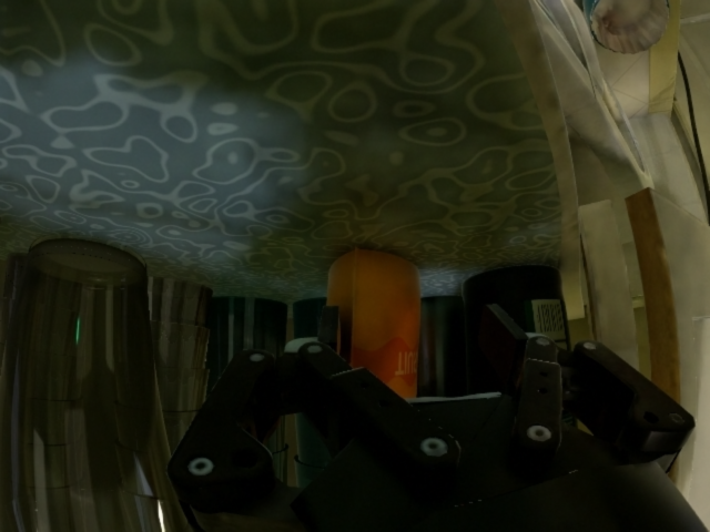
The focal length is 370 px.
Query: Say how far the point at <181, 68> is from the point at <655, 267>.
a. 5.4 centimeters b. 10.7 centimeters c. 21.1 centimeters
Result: c
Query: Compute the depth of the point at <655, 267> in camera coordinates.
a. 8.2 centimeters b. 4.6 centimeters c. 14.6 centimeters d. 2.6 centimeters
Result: c
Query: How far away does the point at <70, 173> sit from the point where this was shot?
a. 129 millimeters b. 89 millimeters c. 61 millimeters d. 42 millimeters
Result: b
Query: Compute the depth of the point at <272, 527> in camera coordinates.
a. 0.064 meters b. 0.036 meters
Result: a
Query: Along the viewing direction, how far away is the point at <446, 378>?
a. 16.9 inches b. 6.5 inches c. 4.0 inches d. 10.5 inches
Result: d
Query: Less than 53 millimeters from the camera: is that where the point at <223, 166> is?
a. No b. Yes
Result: a
